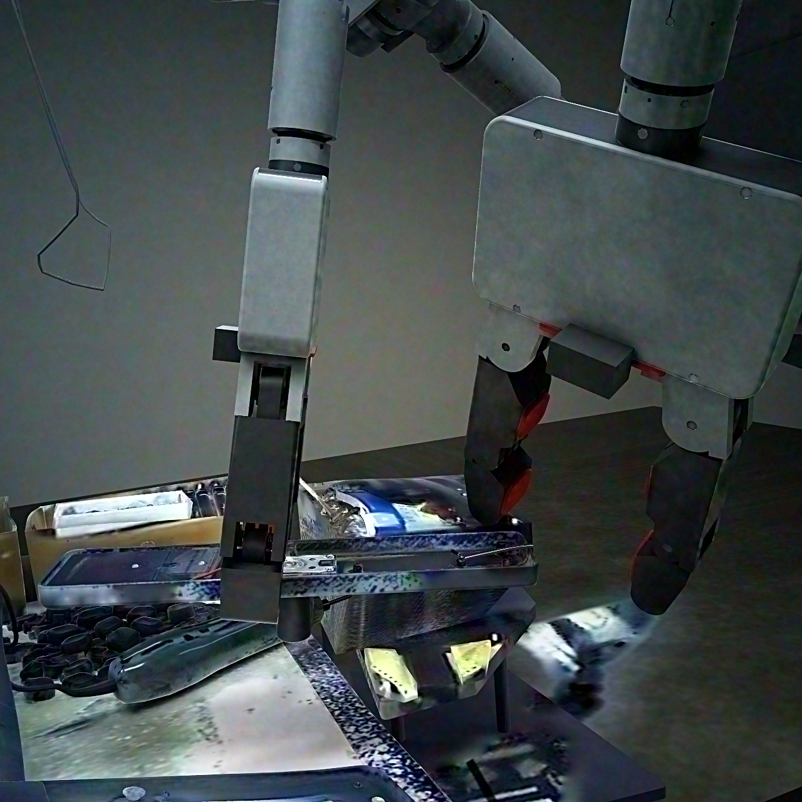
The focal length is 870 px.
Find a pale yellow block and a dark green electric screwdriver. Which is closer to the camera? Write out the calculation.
Pale yellow block: at (473, 658), depth ~ 131.7 cm
Dark green electric screwdriver: at (136, 683), depth ~ 73.3 cm
Compare the depths: 73.3 < 131.7
Answer: dark green electric screwdriver
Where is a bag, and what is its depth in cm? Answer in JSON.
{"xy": [433, 499], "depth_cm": 132.5}
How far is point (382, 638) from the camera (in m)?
1.42
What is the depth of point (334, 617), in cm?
140.0
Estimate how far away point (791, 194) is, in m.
0.39
